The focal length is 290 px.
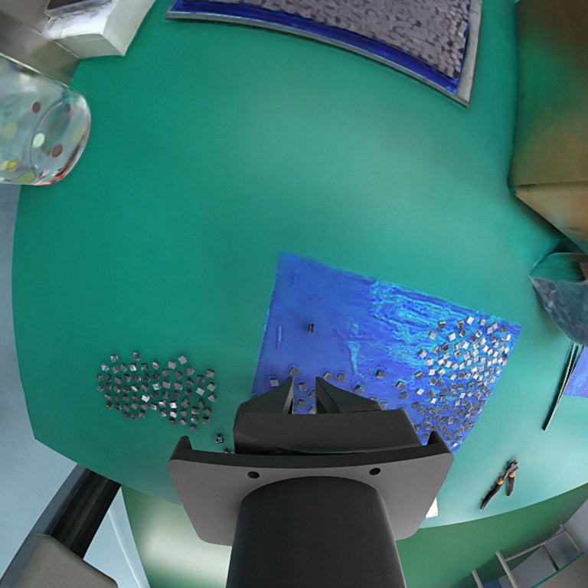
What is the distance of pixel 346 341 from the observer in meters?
0.21

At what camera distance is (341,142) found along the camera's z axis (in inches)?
6.83

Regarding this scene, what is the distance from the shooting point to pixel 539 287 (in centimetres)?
19.4

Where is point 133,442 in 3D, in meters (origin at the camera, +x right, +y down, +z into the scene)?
(-0.162, 0.150, 0.232)

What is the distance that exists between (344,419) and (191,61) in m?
0.24

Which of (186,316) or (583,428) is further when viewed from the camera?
(583,428)

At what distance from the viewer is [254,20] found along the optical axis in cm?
14.2

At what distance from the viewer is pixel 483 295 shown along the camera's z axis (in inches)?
7.96

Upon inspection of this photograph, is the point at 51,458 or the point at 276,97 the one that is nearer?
the point at 276,97

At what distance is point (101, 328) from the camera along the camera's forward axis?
0.662ft

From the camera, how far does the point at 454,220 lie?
187mm

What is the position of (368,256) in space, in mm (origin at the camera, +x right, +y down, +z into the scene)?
(52, -26, 193)

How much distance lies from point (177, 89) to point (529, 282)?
33.3cm

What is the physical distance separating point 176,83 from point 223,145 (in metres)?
0.07

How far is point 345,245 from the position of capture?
0.19 metres

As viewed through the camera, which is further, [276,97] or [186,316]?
[186,316]

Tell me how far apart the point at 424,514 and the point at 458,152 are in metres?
0.23
